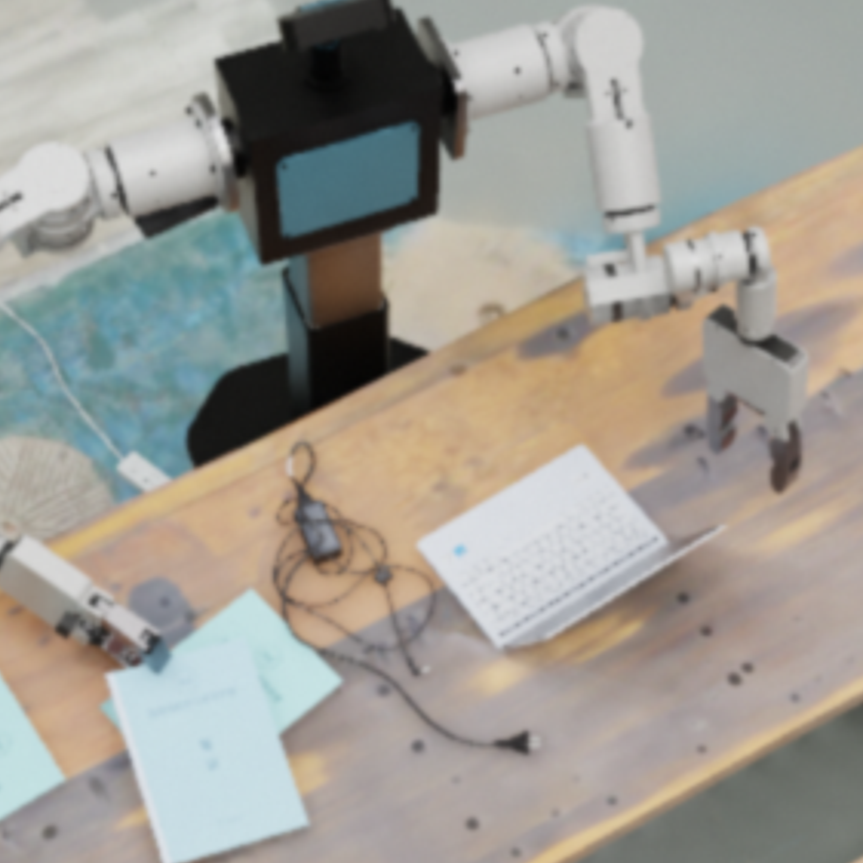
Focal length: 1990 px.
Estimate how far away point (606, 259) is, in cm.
292.7
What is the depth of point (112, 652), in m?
2.910
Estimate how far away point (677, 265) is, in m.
2.587
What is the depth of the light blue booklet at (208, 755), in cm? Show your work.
Physical span ≈ 29.3 cm
Edge pixels: (177, 654), (236, 847)
Apparent span = sqrt((236 - 177)^2 + (847 - 654)^2) = 202 px
Distance = focal length * physical span / apparent span = 1990 * 29.3 / 202 = 288.6 cm
